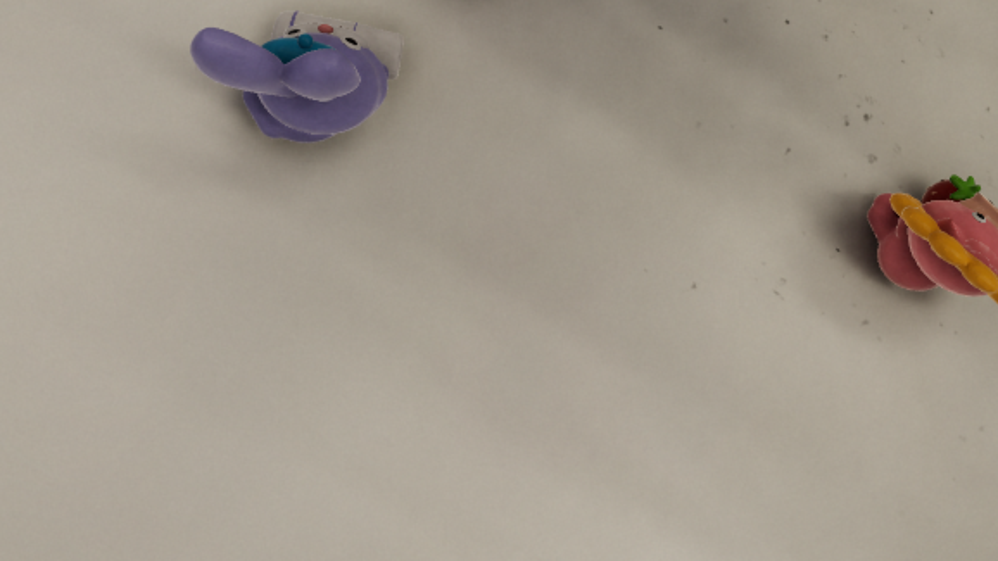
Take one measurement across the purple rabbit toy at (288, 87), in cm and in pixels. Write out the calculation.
Physical span ≈ 4.1 cm
Opposite edges: (278, 138), (303, 12)
Span in pixels = √((303 - 278)² + (138 - 12)²) = 128 px
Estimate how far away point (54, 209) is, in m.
0.236
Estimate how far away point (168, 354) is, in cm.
23.5
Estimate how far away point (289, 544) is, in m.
0.232
